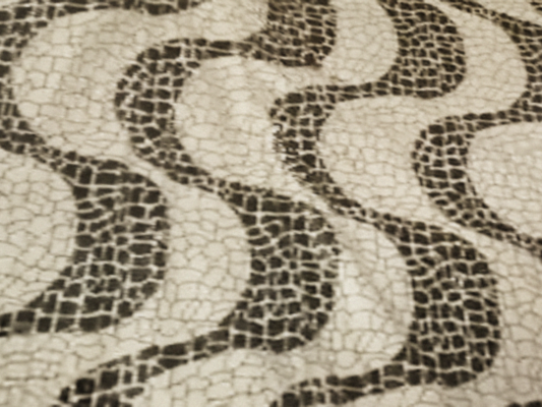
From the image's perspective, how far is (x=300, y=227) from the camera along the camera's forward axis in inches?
11.27

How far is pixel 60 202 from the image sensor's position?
0.27 meters

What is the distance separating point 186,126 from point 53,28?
0.242 ft

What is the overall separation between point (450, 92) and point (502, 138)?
0.119ft

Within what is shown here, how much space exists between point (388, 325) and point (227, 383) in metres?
0.07

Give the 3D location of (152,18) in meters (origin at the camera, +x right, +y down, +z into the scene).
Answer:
(-0.056, -0.087, 0.311)

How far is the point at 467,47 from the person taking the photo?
1.208ft

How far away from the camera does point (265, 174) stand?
29.7 cm

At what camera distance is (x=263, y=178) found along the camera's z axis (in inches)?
11.66

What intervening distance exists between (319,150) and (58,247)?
124mm

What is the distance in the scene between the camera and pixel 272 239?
28.1cm

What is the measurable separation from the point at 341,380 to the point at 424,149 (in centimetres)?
12.8

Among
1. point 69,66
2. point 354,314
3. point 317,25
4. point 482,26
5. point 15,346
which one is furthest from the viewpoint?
point 482,26

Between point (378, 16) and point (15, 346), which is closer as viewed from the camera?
point (15, 346)

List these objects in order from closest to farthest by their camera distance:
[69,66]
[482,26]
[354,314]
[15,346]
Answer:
[15,346]
[354,314]
[69,66]
[482,26]

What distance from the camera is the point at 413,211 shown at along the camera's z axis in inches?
11.89

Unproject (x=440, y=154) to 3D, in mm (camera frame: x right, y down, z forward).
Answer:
(83, -24, 325)

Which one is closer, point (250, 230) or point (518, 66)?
point (250, 230)

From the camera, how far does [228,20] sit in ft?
1.07

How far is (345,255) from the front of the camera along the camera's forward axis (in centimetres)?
28.2

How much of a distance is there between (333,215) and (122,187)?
9.2cm

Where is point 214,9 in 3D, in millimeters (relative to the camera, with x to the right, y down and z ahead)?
(-28, -95, 325)
